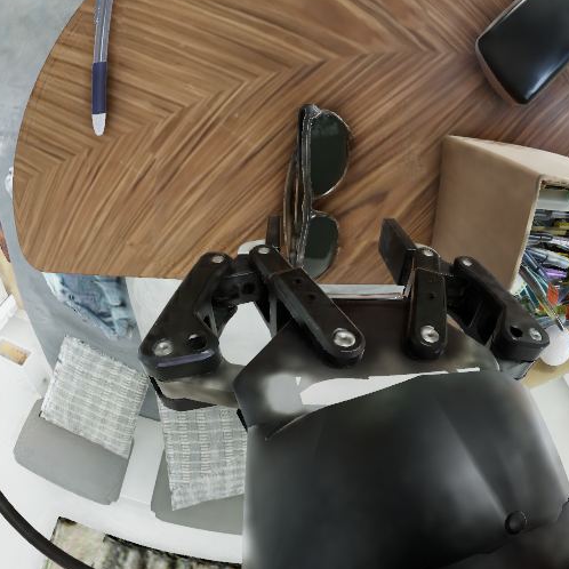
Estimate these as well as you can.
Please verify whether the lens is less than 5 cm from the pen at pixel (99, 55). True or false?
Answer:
False.
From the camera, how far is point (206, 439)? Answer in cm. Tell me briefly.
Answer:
Around 92.9 cm.
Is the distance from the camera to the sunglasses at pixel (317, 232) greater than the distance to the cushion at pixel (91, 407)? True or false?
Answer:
False.
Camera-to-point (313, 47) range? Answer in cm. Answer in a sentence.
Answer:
I'd estimate 14.9 cm.
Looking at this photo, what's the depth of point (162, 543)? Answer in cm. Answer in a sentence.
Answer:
I'd say 95.3 cm.
